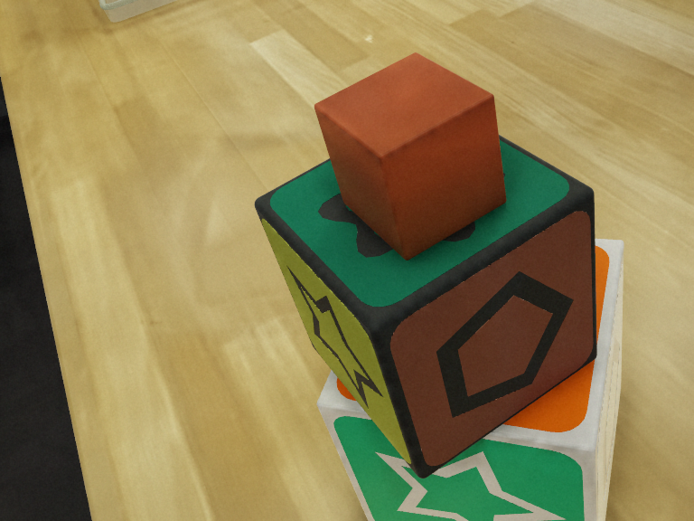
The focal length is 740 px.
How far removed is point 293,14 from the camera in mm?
544

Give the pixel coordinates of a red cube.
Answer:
[410,156]

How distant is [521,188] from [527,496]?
3.30 inches

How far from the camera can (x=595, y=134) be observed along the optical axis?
358mm

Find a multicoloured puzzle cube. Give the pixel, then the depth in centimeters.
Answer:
(398, 352), 13.9 centimeters

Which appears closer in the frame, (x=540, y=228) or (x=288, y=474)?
(x=540, y=228)

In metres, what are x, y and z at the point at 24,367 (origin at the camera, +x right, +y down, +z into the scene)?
(-0.634, 0.211, 1.452)

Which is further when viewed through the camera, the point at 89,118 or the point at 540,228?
the point at 89,118

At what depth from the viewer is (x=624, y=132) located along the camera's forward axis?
1.160ft

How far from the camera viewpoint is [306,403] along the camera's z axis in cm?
28.0

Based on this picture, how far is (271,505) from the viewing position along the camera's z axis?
25.2 centimetres

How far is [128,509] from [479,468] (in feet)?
0.465

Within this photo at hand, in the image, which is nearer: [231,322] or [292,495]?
[292,495]

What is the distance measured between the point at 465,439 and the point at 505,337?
28 millimetres

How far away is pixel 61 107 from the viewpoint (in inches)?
20.60

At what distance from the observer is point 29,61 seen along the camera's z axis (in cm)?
60.0

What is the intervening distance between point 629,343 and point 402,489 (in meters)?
0.109

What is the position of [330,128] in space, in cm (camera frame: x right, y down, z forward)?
(-0.3, -2.5, 14.1)

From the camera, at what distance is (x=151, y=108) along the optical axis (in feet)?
1.606
